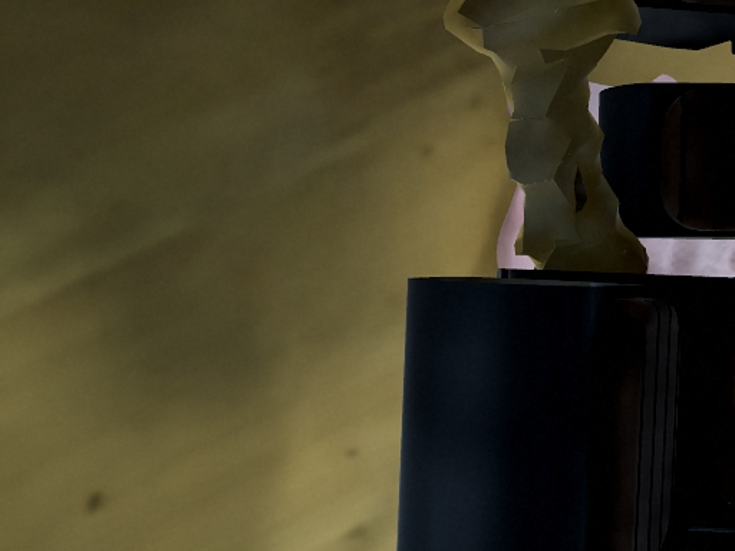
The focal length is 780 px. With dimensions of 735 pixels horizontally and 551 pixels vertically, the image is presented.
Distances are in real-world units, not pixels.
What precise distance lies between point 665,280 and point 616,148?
0.129 ft

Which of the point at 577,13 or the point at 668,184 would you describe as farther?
the point at 668,184

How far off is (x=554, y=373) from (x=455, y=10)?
0.126 ft

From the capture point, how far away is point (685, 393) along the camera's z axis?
64 millimetres

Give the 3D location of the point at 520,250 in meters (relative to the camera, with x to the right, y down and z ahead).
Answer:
(0.015, -0.003, 0.079)

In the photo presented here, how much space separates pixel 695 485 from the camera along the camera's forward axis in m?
0.063

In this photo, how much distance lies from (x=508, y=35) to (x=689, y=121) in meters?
0.042

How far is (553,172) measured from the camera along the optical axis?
2.78 inches

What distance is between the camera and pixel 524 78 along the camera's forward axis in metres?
0.069

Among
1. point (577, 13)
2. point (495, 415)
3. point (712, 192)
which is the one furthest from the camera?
point (712, 192)

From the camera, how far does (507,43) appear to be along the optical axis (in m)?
0.065

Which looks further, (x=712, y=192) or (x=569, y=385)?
(x=712, y=192)

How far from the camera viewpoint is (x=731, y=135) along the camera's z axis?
3.76 inches

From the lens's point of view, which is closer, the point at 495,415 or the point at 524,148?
the point at 495,415

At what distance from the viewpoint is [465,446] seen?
4.2cm

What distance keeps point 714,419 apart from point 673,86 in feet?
0.170

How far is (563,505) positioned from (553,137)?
3.7 centimetres

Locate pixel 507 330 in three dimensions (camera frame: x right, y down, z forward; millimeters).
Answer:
(7, 3, 42)

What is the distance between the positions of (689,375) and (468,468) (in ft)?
0.099

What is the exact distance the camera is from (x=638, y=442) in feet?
0.147

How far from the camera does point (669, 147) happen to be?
96 millimetres

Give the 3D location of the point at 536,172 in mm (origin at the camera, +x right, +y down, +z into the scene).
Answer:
(16, -9, 72)

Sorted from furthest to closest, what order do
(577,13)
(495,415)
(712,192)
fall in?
(712,192) → (577,13) → (495,415)
